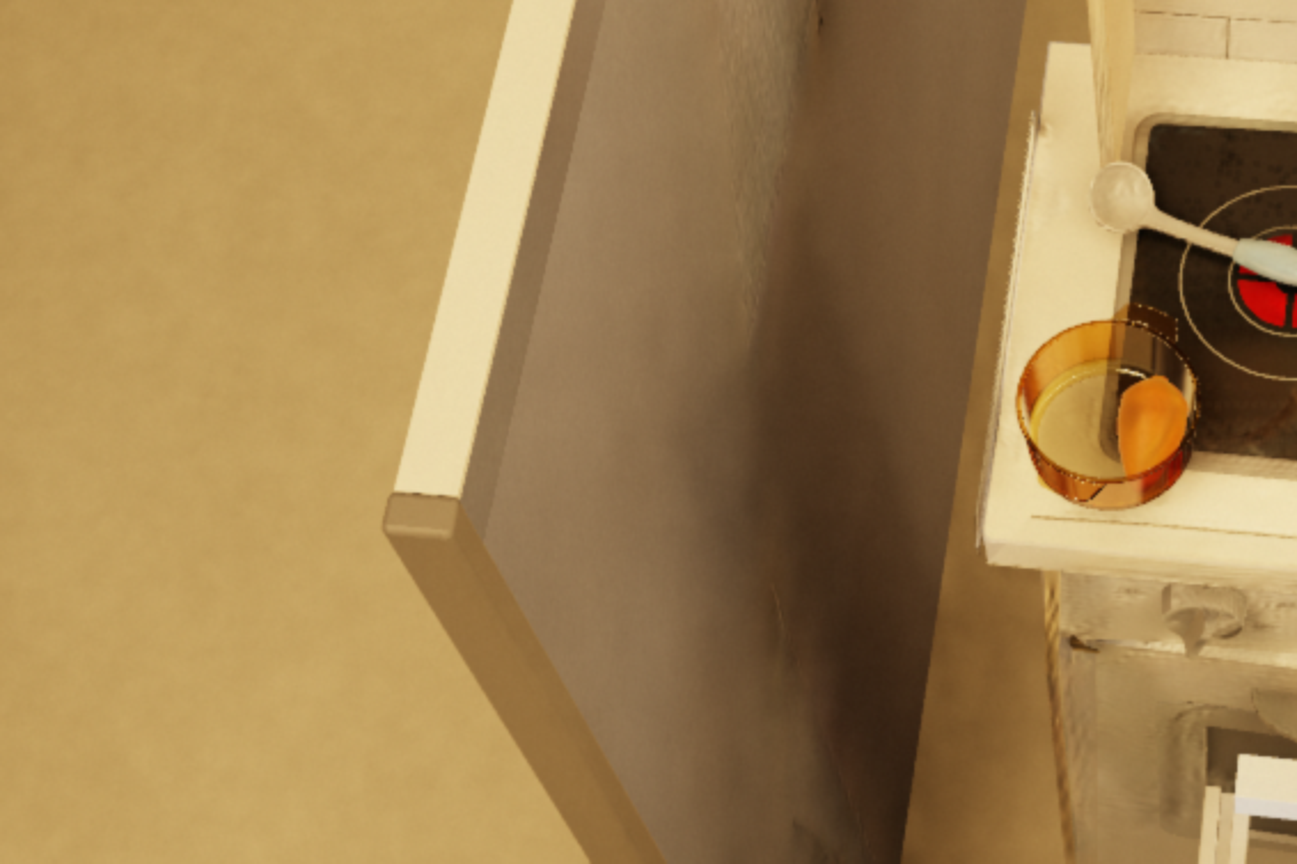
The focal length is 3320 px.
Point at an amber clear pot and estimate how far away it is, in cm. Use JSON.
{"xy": [1080, 370], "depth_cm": 157.4}
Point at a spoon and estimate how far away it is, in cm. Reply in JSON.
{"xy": [1110, 207], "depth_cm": 162.1}
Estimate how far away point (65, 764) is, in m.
2.268
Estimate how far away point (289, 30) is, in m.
2.580
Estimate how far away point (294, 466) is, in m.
2.375
